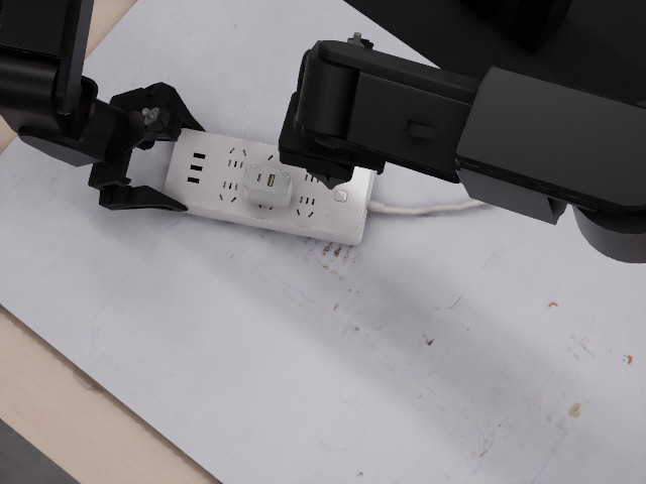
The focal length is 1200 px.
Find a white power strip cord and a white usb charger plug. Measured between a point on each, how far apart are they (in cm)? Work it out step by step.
White power strip cord: pixel (430, 208), depth ~ 127.9 cm
White usb charger plug: pixel (276, 191), depth ~ 121.6 cm
Gap in the image plane ~ 16.3 cm
Depth gap = 127.9 - 121.6 = 6.3 cm
Total distance = sqrt(gap in the image plane**2 + depth gap**2) = sqrt(16.3**2 + 6.3**2) = 17.5 cm
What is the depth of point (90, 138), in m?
1.18
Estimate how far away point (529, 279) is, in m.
1.27
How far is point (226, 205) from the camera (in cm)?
126.3
